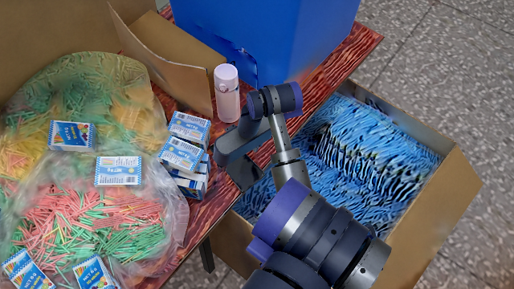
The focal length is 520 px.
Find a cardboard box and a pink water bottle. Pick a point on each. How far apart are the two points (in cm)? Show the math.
Cardboard box: pixel (185, 81), depth ≈ 134.1 cm
Pink water bottle: pixel (232, 103), depth ≈ 139.2 cm
Offset in the image plane ≈ 12.9 cm
Depth offset = 139.2 − 134.1 = 5.1 cm
Distance = √(offset in the image plane² + depth offset²) = √(12.9² + 5.1²) = 13.9 cm
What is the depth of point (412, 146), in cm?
163.7
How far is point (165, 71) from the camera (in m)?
1.343
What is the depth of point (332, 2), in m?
1.315
